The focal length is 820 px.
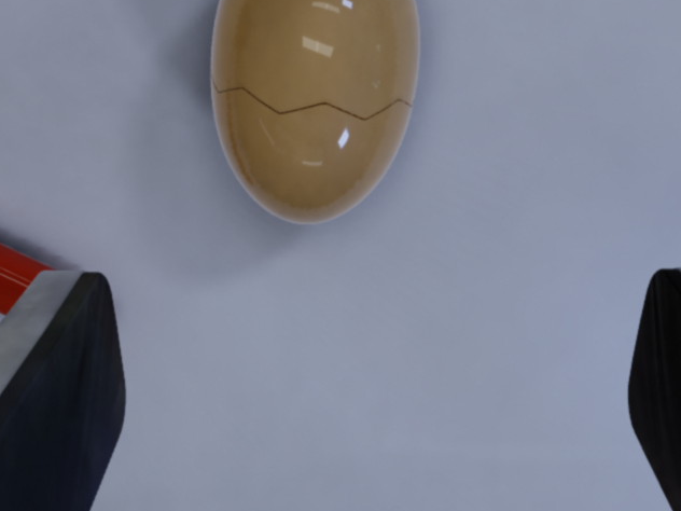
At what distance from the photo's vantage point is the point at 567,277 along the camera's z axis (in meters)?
0.23

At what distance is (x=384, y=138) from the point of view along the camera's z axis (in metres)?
0.17

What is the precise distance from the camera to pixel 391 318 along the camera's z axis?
0.769 feet

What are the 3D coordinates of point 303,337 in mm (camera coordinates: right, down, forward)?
(-11, 24, 238)

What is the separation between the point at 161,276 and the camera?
9.02 inches

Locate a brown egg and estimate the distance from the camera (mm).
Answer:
[346, 161], 169 mm

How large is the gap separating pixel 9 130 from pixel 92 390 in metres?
0.14

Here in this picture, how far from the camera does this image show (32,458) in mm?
71

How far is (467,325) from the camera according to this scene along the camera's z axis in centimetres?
23.5

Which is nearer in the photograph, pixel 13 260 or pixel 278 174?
pixel 278 174

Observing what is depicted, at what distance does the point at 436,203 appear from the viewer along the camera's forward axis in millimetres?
218

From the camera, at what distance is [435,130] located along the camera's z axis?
0.686 ft

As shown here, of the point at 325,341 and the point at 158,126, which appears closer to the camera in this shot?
the point at 158,126

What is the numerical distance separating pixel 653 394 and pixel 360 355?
15.3cm

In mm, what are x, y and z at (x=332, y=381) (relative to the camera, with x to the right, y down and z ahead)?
(-2, 38, 244)

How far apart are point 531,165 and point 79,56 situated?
117 millimetres

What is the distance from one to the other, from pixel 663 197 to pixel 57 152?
15.9 cm

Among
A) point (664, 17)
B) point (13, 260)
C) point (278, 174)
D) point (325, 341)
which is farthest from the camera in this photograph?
point (325, 341)
